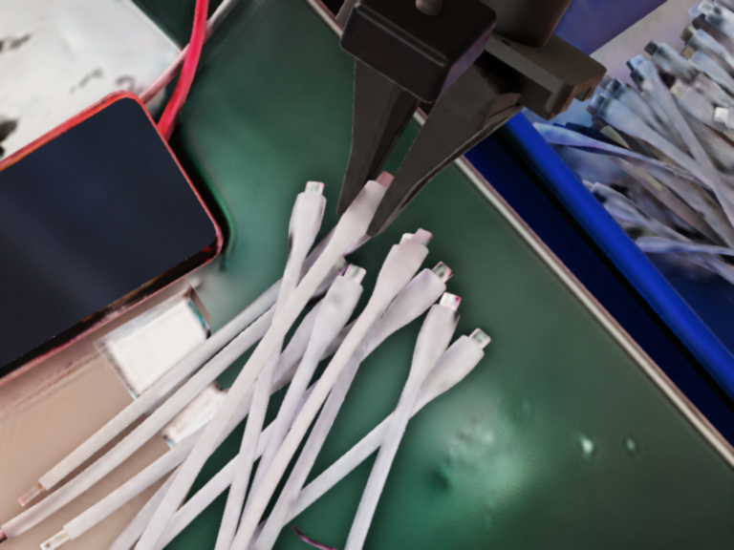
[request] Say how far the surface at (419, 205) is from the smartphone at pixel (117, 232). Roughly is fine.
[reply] Approx. 13 centimeters.
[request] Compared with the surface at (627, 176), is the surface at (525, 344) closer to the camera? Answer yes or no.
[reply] Yes.
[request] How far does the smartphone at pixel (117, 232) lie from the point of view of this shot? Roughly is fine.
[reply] Approx. 108 centimeters.
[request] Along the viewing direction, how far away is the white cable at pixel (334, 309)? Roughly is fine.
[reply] Approx. 107 centimeters.
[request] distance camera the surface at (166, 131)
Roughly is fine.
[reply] Approx. 110 centimeters.
